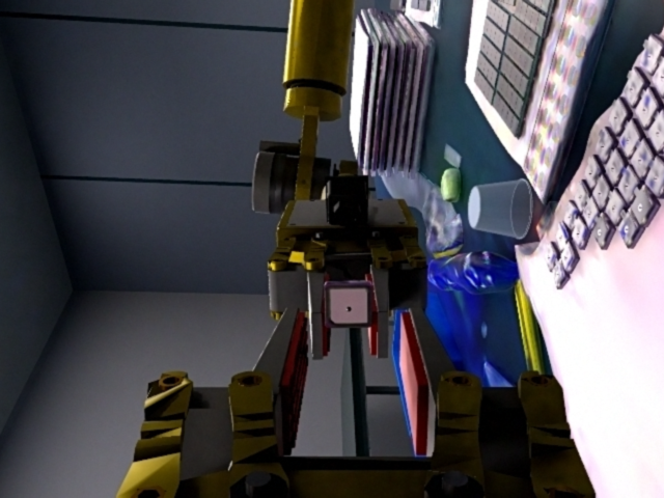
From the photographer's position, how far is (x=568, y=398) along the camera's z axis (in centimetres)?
49.6

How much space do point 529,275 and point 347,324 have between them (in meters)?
0.385

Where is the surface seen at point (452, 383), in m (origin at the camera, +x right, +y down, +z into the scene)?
(0.030, 0.033, 0.145)

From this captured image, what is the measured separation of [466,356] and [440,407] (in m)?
0.848

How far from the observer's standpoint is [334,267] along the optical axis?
35.2 centimetres

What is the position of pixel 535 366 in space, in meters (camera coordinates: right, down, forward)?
(0.221, 0.128, 0.634)

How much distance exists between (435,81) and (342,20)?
2.306ft

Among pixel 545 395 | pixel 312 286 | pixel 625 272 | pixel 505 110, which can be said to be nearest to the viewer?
pixel 545 395

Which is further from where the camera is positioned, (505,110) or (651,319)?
(505,110)

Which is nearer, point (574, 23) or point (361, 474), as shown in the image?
point (361, 474)

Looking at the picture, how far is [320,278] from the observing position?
30.8cm

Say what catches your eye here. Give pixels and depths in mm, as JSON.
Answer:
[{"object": "clear plastic cup", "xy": [499, 201], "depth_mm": 688}, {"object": "square component", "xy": [357, 305], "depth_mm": 262}, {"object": "spotted white tray", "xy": [570, 87], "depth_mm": 578}]

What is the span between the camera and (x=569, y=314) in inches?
19.81

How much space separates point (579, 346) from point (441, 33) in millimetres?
893

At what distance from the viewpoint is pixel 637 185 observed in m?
0.393

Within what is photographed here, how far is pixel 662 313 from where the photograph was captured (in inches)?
14.55

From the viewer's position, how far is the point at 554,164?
0.610m

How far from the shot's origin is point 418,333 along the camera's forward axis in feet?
0.615
